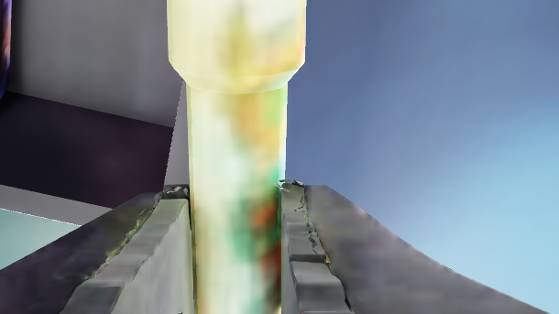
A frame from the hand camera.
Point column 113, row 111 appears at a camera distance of 16.8 cm.
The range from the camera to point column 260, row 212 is 8.1 cm.
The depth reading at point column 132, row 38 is 15.9 cm.
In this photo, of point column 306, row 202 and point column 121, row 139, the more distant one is point column 121, row 139.
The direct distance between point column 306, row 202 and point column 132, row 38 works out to 9.2 cm.
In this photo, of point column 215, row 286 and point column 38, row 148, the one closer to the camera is point column 215, row 286.
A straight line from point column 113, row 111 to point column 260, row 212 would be 9.3 cm long.
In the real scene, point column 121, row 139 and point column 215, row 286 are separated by 8.5 cm, point to point.
